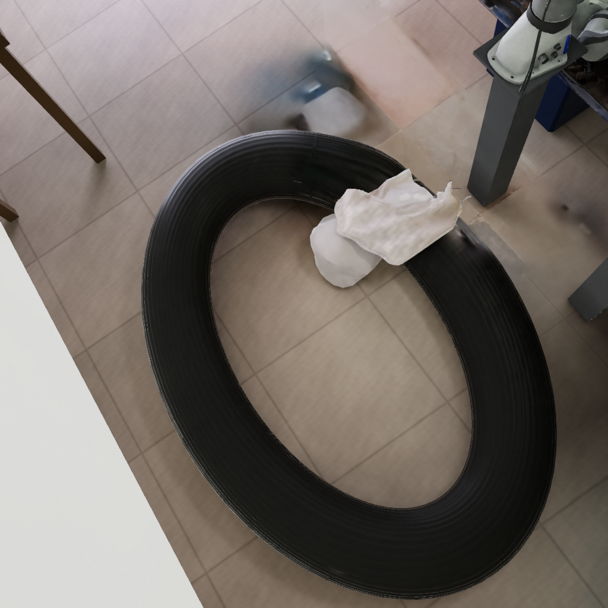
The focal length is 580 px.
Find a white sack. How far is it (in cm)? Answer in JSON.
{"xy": [350, 231], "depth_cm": 222.3}
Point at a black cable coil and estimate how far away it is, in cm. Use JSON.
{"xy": [394, 549], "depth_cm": 189.7}
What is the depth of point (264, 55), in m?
2.81
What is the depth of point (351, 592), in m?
2.08
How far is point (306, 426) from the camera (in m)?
2.27
